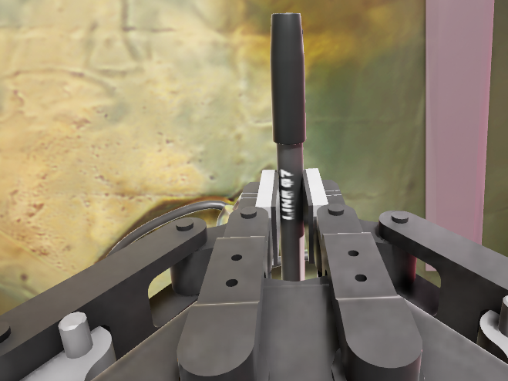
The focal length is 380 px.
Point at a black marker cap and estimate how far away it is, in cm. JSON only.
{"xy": [281, 66], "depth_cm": 13.6}
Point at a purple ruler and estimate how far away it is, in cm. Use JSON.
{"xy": [462, 115], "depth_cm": 21.1}
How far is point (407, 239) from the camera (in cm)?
10.3
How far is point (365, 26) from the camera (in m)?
0.198
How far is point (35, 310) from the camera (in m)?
0.079
